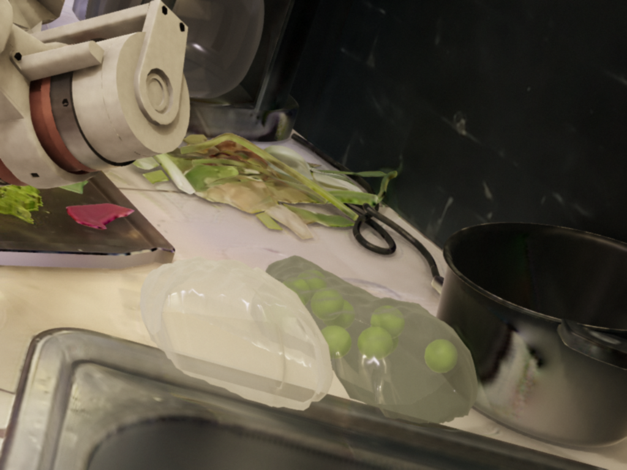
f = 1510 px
From where the camera stands, is the spot at (480, 316) or the spot at (254, 187) closer?
spot at (480, 316)
If I'm looking through this camera, how far away is the clear plastic bag at (270, 338)? In m, please. Just the number.
0.99
Where along the depth axis is the black power cord at (362, 219), counting from the camera? In m, please. Just the number.
1.39
